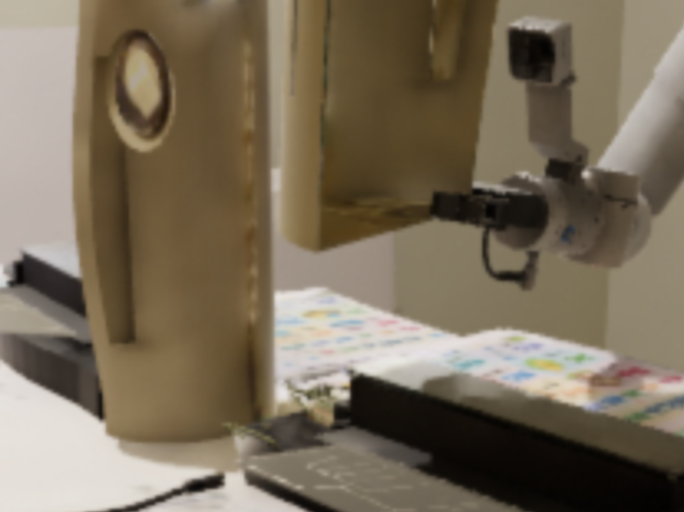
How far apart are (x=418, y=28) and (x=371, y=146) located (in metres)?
0.083

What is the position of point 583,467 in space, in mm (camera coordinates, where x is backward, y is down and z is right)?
(-774, 129, 148)

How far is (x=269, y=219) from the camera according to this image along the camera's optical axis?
108.5 centimetres

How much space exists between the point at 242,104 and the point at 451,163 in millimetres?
233

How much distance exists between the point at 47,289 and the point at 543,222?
612mm

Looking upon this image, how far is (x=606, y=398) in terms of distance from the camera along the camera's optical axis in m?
1.063

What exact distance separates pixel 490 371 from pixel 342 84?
1.287ft

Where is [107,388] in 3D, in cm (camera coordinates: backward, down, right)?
(-106.3, 11.1, -19.6)

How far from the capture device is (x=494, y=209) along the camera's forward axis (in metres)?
0.862

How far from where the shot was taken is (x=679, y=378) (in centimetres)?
111.8

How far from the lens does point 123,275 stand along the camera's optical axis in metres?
1.042

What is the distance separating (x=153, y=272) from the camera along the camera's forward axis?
1.029 meters

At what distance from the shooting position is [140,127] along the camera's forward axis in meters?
0.529

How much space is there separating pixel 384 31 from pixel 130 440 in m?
0.424

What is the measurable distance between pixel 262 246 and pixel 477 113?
28.4cm

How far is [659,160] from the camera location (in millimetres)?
1297

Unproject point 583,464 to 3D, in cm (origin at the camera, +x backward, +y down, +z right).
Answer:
(-77.3, 12.7, 14.8)

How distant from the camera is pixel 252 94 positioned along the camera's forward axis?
1.040 m
